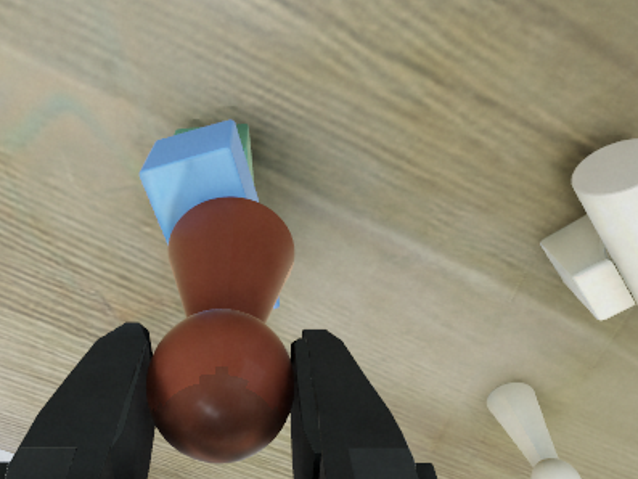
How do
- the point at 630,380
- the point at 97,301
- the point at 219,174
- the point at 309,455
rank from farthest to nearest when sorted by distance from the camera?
the point at 630,380, the point at 97,301, the point at 219,174, the point at 309,455

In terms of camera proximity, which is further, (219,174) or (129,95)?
(129,95)

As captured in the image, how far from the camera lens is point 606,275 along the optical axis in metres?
0.218

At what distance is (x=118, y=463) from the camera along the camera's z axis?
0.083 meters

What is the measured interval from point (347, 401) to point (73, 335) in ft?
0.652

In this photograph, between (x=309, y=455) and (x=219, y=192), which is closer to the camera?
(x=309, y=455)

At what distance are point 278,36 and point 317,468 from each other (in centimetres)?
15.1

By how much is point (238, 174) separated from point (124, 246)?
10.0 cm

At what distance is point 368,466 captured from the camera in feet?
0.268

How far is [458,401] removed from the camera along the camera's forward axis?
11.51 inches

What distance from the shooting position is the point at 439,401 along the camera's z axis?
0.955 ft

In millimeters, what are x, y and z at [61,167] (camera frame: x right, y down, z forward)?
(-108, -30, 200)

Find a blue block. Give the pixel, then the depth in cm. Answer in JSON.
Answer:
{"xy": [182, 182], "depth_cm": 14.7}

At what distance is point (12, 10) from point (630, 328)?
12.19 inches

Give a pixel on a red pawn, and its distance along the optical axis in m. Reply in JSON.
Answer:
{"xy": [208, 389], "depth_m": 0.094}

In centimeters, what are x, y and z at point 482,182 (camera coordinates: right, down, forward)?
(6.7, -2.4, 22.5)

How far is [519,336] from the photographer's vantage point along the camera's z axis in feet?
0.893

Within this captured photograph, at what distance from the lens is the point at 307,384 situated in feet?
0.325

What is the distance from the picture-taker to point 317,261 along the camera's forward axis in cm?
23.7
